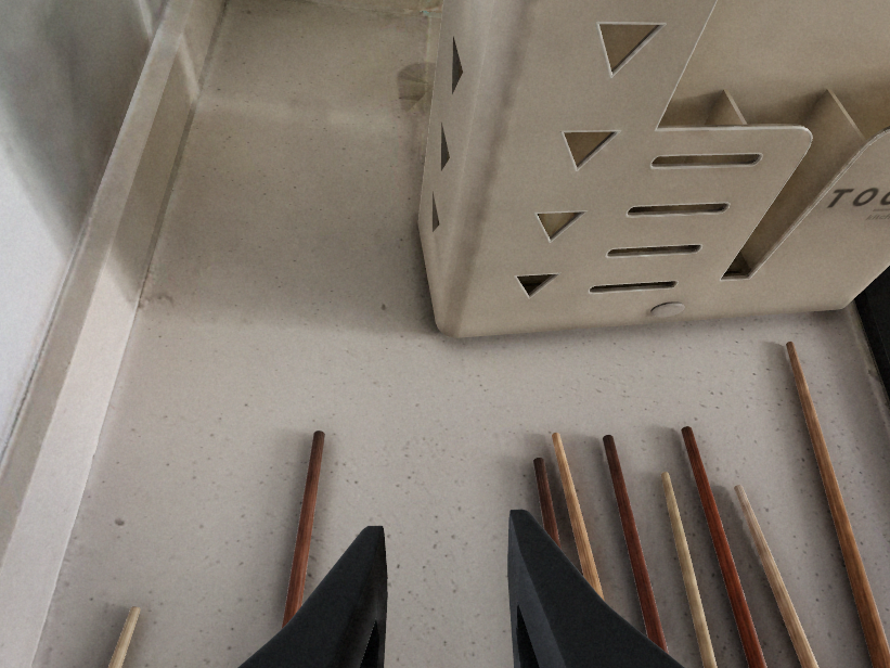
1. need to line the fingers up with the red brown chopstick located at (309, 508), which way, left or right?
left
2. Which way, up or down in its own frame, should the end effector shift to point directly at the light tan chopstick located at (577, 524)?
down
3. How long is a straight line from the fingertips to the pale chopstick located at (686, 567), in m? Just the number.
0.194
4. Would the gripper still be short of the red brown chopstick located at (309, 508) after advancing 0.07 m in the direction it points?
Yes.
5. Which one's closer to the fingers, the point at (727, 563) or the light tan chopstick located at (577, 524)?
light tan chopstick located at (577, 524)
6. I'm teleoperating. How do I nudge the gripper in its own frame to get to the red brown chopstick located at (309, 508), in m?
left: 0.054, then down: 0.094, then forward: 0.121
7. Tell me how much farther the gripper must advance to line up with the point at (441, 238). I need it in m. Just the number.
0.189
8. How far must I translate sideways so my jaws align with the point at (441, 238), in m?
left: 0.002
